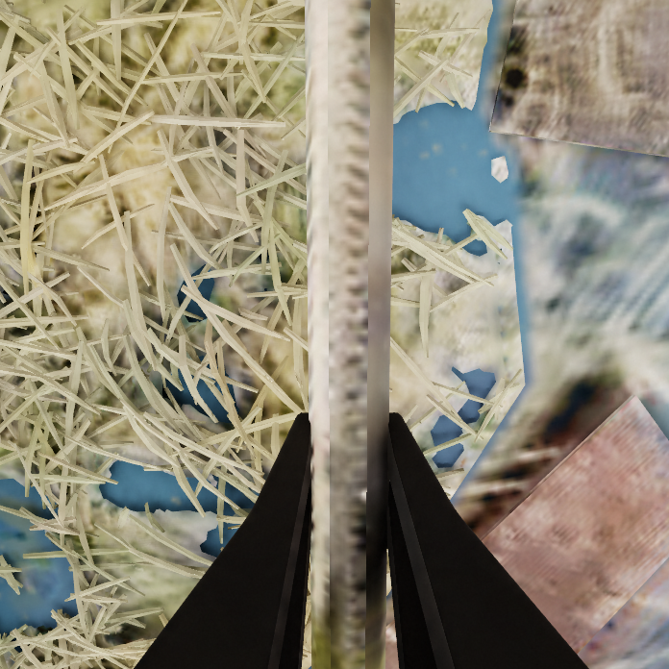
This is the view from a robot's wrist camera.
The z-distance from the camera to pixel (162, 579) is 21.1 centimeters.
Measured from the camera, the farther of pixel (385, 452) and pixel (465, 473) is pixel (465, 473).
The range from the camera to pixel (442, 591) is 6.4 centimeters.
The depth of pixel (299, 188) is 18.6 centimeters.
